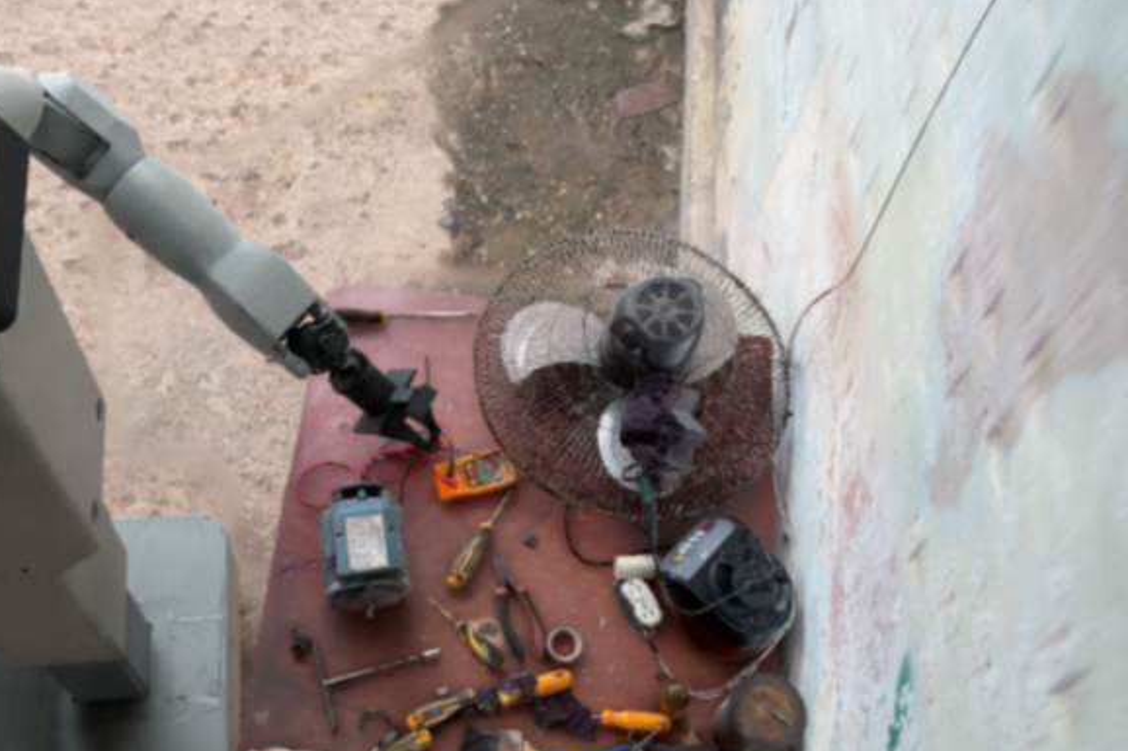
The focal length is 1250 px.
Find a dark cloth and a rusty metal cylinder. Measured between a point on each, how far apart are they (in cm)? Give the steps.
Dark cloth: at (574, 716), depth ≈ 159.2 cm
Rusty metal cylinder: at (750, 720), depth ≈ 152.4 cm
Gap across the image ≈ 21.0 cm
Depth gap = 159.2 - 152.4 = 6.8 cm
Straight-line distance = √(gap across the image² + depth gap²) = √(21.0² + 6.8²) = 22.1 cm
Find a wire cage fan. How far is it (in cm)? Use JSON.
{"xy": [660, 354], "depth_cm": 160.9}
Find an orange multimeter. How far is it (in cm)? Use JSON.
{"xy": [457, 476], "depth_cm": 171.2}
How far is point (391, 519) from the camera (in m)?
1.550
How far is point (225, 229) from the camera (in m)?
1.579
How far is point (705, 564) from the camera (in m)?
1.614
